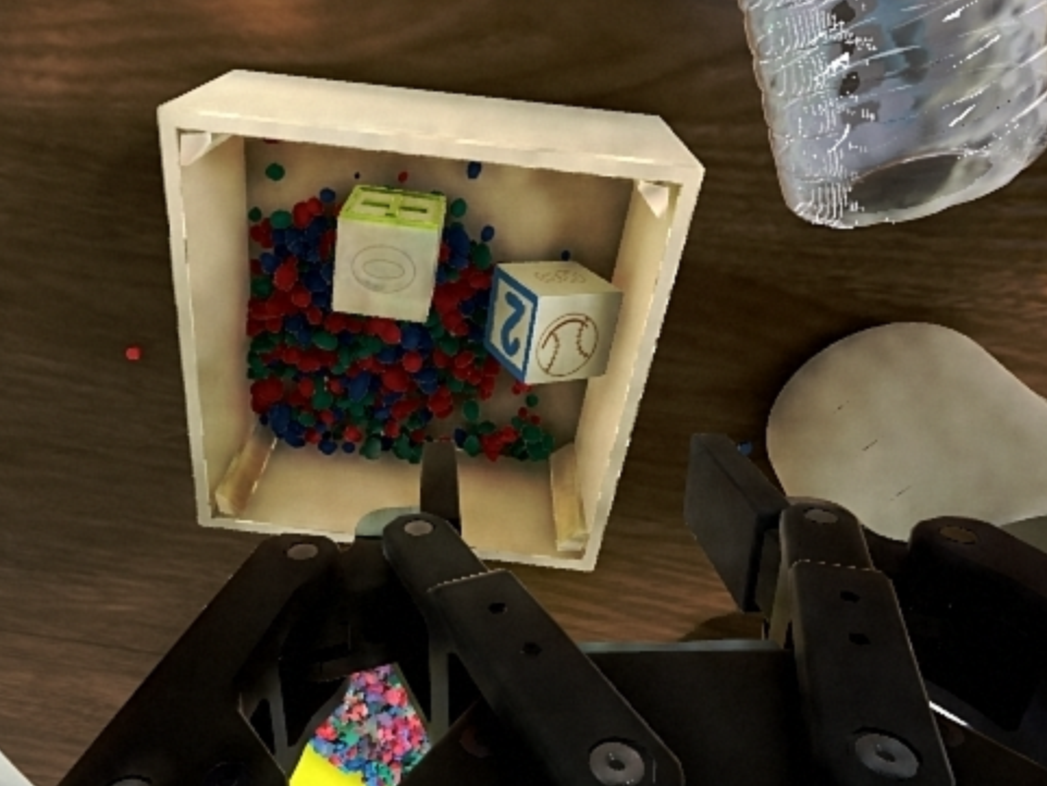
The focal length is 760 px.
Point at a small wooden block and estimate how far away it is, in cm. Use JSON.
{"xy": [549, 299], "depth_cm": 21.9}
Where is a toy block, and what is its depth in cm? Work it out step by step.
Pixel: (384, 286)
Endpoints: (378, 315), (395, 189)
Apparent span = sqrt((395 - 378)^2 + (315 - 189)^2) = 127 px
Real span: about 3.9 cm
Depth = focal length * real span / apparent span = 760 * 3.9 / 127 = 23.3 cm
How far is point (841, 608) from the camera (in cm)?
9.4
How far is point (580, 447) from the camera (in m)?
0.276
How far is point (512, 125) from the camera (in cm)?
20.0
